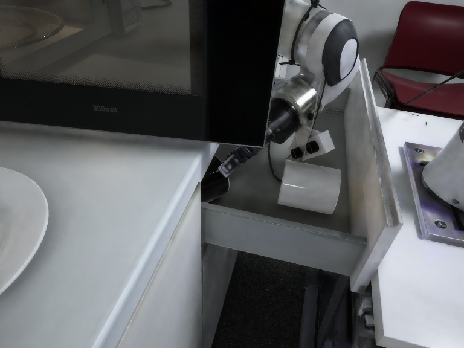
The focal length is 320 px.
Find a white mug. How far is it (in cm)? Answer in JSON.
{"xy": [309, 191], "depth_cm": 54.4}
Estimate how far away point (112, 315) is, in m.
0.226
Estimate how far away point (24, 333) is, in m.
0.211
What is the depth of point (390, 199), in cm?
43.4
